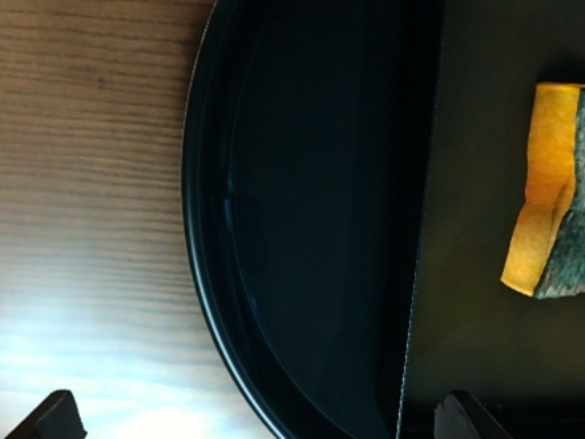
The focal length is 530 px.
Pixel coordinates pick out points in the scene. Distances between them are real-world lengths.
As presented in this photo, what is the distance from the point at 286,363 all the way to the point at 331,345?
24 millimetres

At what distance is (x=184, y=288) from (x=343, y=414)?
10.4cm

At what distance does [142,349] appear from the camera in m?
0.240

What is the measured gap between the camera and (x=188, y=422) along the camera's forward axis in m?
0.250

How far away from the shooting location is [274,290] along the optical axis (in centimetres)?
24.5

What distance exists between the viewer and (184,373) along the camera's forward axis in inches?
9.67

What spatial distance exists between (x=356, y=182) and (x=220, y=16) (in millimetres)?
93

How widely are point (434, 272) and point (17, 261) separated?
0.188m

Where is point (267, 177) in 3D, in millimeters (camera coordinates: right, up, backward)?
(-11, 18, -235)

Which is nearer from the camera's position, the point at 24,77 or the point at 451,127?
the point at 24,77

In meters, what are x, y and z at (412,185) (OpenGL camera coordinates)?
(0.049, 0.014, -0.218)

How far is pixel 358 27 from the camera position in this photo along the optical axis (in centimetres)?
23.3

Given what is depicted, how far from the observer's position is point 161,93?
0.224m

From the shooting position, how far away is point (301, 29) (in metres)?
0.228

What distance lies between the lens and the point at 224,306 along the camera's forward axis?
0.731 feet

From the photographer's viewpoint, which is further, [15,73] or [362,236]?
[362,236]

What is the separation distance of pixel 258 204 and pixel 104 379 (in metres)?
0.109

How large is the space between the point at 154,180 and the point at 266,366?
0.324 ft

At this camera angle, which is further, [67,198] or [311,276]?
[311,276]

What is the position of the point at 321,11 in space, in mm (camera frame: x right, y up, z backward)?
(12, 88, -229)

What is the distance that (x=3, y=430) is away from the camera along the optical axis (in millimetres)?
232
